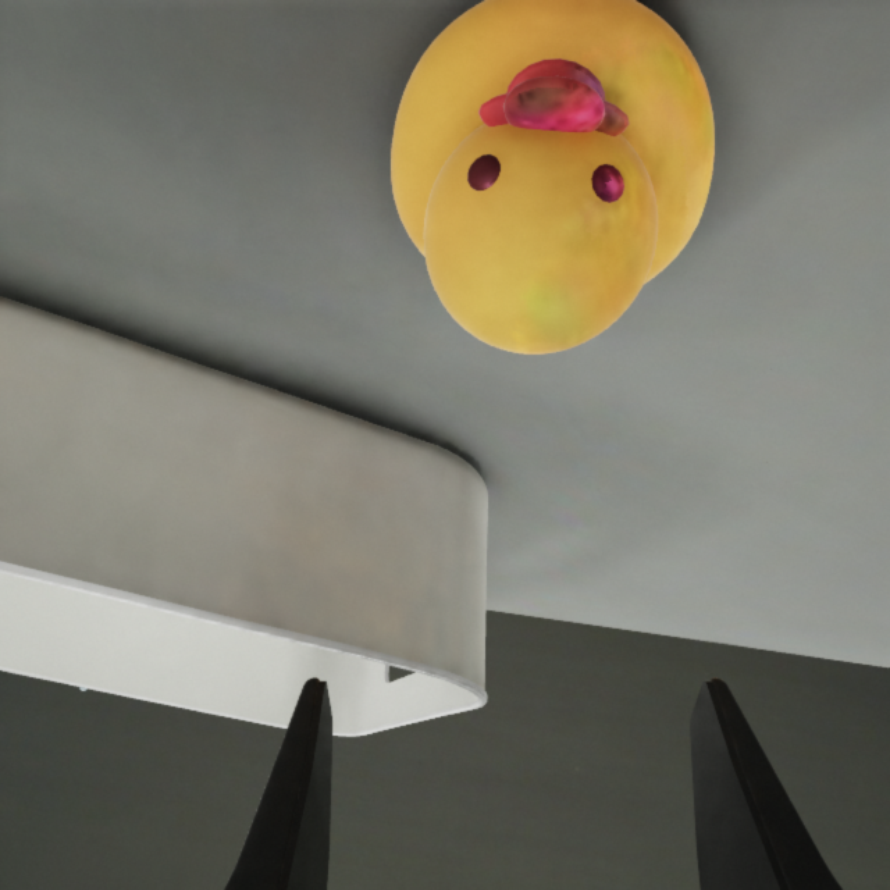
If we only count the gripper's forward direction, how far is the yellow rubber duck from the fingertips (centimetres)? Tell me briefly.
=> Around 4.1 cm to go.
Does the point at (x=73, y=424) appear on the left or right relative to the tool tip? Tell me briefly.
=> Left.
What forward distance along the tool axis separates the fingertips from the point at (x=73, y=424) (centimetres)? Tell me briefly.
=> The point at (x=73, y=424) is 12.3 cm ahead.
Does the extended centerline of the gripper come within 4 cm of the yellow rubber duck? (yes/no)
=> No.
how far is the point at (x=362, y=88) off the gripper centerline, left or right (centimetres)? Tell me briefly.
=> From here, 2.8 cm left.
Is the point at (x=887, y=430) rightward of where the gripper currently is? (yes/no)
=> Yes.
